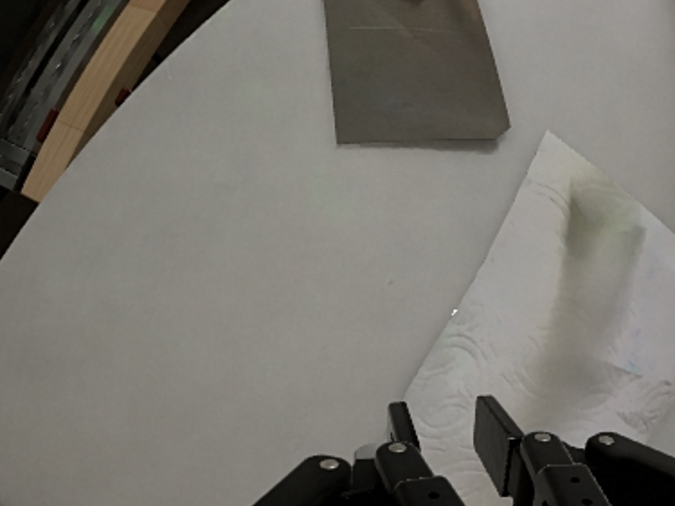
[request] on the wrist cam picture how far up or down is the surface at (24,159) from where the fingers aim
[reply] Up 12.5 centimetres.
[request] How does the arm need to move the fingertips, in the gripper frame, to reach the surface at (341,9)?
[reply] Left 3.7 centimetres, up 20.9 centimetres and forward 13.0 centimetres.
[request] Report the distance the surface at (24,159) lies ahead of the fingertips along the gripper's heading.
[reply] About 12.0 centimetres.
